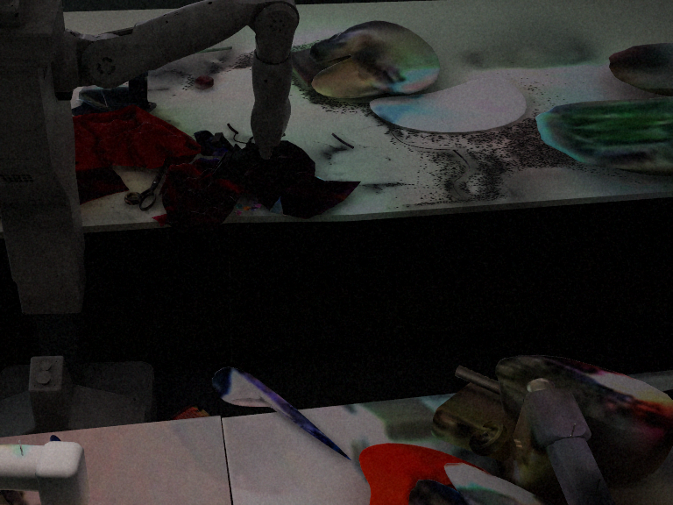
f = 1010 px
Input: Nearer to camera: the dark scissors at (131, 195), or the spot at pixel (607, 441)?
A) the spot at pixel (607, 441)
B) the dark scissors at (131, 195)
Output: A)
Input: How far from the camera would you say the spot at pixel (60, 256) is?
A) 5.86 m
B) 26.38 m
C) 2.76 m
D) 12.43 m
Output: C)
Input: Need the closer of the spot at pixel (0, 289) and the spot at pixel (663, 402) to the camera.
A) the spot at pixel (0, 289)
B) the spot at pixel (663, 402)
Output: B)
